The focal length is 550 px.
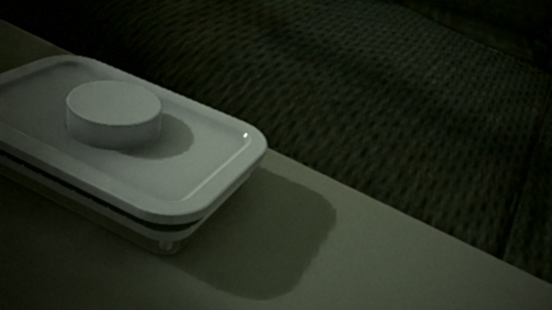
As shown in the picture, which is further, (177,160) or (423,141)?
(423,141)

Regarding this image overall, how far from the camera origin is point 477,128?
0.62 meters

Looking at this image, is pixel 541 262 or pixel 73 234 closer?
pixel 73 234

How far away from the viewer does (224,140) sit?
313mm

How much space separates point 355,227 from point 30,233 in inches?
6.95

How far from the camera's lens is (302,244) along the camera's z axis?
0.993 ft

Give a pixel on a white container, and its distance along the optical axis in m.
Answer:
(151, 196), 0.254 m

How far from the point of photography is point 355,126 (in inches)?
20.93

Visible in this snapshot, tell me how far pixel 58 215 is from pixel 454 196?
0.35 meters

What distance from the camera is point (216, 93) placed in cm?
52.4

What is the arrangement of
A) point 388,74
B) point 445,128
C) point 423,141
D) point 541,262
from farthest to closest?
point 388,74 > point 445,128 > point 423,141 > point 541,262

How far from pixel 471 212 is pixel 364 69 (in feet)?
0.74

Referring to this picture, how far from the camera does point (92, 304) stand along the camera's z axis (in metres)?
0.24

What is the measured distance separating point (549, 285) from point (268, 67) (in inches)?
13.47

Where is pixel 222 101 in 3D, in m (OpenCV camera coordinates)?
(-0.050, -0.050, 0.517)

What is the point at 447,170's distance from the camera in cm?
52.8

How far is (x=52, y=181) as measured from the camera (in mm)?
273

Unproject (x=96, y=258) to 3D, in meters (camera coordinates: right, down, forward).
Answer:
(-0.086, 0.050, 0.264)
